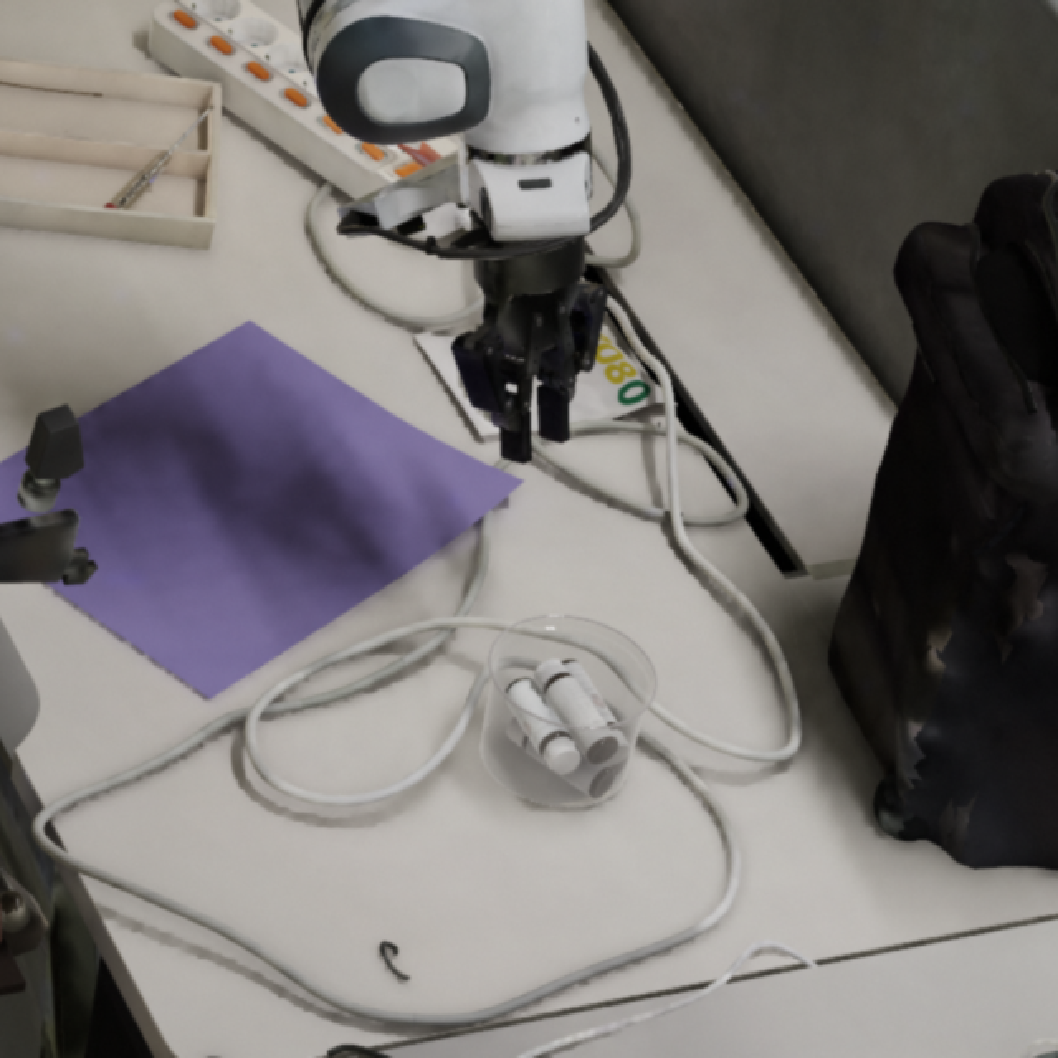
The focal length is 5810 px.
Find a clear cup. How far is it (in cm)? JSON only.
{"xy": [544, 756], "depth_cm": 377.8}
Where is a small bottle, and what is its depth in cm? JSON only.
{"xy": [561, 688], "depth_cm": 380.7}
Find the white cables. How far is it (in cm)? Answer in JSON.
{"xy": [731, 587], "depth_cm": 399.5}
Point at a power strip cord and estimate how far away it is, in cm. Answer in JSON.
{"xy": [324, 252], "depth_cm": 422.5}
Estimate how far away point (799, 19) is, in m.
4.281
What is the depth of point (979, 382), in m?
3.701
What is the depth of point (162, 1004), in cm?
360.5
